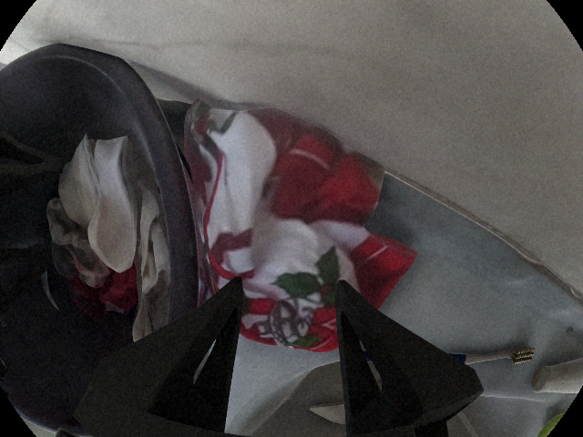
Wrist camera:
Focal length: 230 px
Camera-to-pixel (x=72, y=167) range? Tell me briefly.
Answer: Around 18.1cm.
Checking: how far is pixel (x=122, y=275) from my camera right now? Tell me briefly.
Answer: Roughly 21.1cm from the viewpoint.
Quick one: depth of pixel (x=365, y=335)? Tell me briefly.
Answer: Maybe 6.5cm.
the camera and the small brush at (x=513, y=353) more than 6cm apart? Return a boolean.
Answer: True
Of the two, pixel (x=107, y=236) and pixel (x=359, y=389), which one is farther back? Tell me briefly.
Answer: Pixel (x=107, y=236), by depth.
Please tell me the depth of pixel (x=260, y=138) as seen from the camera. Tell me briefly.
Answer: It's roughly 10.2cm from the lens.
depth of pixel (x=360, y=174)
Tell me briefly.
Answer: I'd estimate 11.8cm.
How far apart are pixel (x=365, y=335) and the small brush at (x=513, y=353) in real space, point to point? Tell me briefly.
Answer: Just about 19.8cm.
